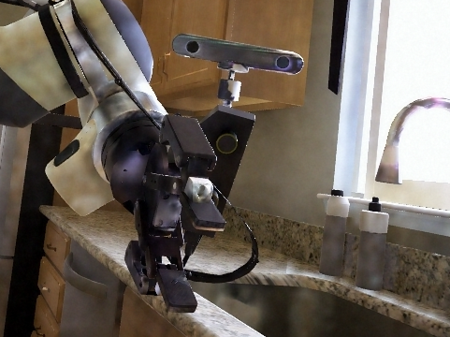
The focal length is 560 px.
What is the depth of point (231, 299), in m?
1.322
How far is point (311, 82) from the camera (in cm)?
176.2
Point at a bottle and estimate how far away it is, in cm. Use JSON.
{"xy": [369, 275], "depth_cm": 130.0}
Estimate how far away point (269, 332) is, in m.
1.346
